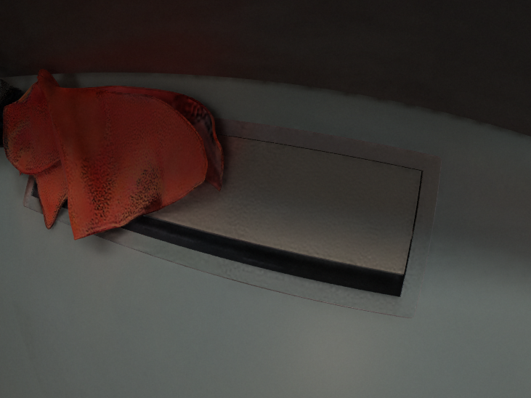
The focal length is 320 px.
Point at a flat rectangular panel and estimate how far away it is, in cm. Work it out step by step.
Pixel: (348, 222)
Edge pixels: (273, 248), (293, 146)
Size in pixels = √((293 − 273)² + (248 − 146)²) = 104 px
Real size ≈ 7.7 cm
Depth = focal length × real size ÷ size in pixels = 320 × 7.7 ÷ 104 = 23.7 cm
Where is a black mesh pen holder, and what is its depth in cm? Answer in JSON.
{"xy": [18, 94], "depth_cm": 30.6}
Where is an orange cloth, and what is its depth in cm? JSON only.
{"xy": [54, 126], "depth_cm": 22.7}
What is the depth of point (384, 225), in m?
0.219
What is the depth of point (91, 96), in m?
0.249
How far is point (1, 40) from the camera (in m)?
0.189
